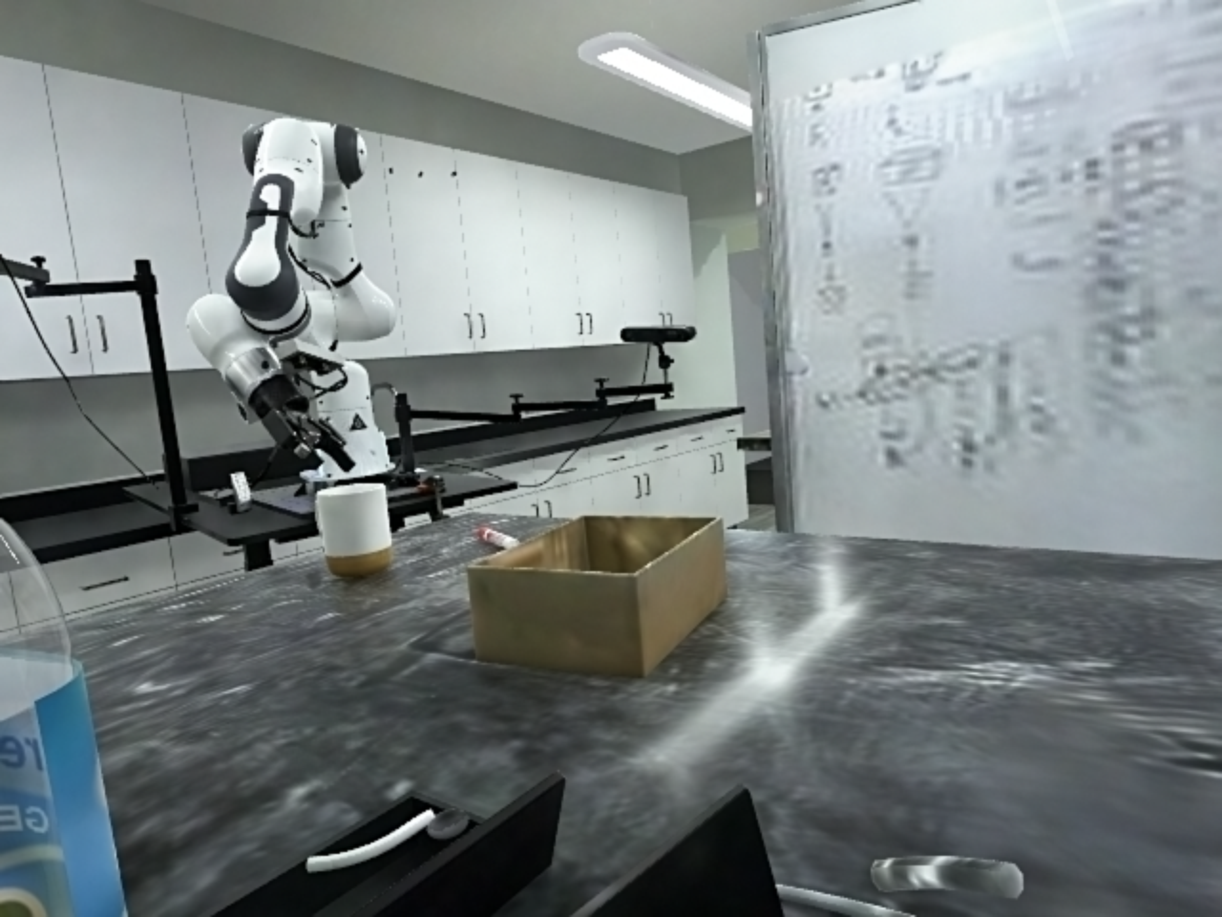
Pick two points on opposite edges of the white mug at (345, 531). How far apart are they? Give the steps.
Actual span: about 8.7 cm
Edges: (321, 534), (389, 526)
Apparent span = sqrt((389 - 321)^2 + (534 - 526)^2) = 68 px
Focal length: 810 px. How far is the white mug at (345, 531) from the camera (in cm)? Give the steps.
Distance from the camera = focal length * actual span / apparent span = 810 * 8.7 / 68 = 103.6 cm
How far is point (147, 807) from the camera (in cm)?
50.9
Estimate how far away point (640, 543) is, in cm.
87.9
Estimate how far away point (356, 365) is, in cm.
167.5
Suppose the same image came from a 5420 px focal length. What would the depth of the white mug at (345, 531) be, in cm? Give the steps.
Distance from the camera = focal length * actual span / apparent span = 5420 * 8.7 / 68 = 693.4 cm
